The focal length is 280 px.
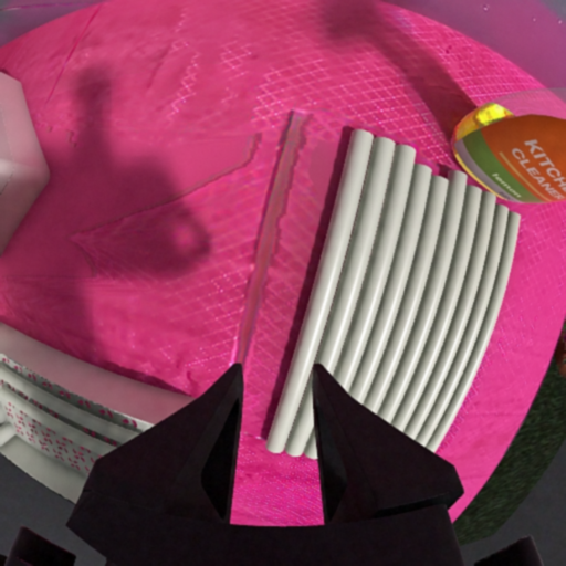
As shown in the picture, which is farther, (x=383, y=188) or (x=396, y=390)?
(x=396, y=390)

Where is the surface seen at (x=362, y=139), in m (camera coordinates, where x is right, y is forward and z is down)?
(0.059, 0.182, -0.107)

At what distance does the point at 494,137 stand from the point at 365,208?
0.372 feet

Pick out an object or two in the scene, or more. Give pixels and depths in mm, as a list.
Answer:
- white plastic tube (357, 148): 184 mm

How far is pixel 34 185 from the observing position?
0.19 metres

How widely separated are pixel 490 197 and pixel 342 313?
0.550 feet

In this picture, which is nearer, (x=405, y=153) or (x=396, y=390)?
(x=405, y=153)

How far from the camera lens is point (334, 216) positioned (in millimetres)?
195

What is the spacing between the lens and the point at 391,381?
0.22m

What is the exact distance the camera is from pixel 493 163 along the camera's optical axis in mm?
152

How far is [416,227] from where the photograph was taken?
0.19 meters

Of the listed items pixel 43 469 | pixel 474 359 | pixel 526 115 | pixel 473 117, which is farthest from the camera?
pixel 43 469

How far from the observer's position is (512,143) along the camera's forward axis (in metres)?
0.12

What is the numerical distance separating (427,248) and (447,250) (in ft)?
0.06

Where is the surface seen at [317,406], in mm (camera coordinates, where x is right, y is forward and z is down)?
(14, 100, 48)

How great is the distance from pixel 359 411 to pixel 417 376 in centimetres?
17.9

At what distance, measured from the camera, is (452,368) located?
0.696ft

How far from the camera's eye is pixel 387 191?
0.19 metres
